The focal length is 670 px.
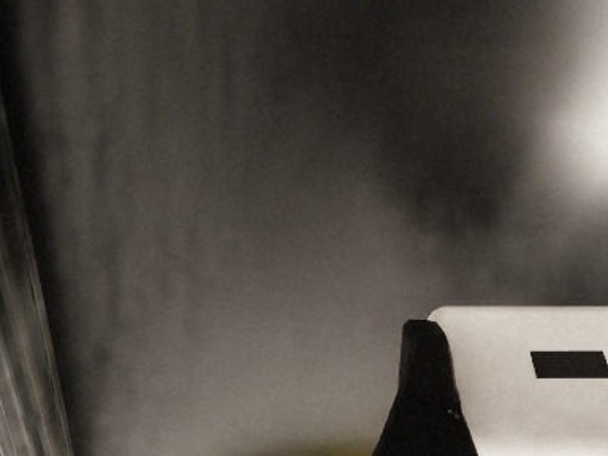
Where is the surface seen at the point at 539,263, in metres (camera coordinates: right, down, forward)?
(0.058, 0.009, 0.163)

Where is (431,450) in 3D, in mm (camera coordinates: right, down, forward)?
(14, 25, 77)

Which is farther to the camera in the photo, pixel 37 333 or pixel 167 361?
pixel 167 361

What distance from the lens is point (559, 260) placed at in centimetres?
16.2

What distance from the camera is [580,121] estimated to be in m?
0.131

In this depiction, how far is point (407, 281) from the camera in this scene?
0.554ft

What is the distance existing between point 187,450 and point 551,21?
0.188 metres

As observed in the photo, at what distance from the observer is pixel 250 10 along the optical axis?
0.116m

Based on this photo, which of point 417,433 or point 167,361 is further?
point 167,361

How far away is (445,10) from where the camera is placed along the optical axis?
0.375 feet

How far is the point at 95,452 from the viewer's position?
24.1 cm

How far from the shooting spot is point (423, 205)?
0.149m

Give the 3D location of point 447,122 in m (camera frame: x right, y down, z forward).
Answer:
(0.029, -0.021, 0.132)

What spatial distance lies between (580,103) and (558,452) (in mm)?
65

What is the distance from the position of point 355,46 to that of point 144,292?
0.089 meters

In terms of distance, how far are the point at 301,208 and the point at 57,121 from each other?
54mm

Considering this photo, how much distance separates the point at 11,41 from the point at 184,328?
0.091 meters

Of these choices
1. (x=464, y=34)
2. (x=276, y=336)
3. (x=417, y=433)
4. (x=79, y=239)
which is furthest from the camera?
(x=276, y=336)

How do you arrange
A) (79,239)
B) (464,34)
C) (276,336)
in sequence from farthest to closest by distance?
(276,336)
(79,239)
(464,34)

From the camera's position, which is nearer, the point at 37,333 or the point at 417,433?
the point at 417,433

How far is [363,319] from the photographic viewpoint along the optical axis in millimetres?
181

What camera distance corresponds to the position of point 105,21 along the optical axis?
118 mm

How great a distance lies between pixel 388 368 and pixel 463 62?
0.105 m
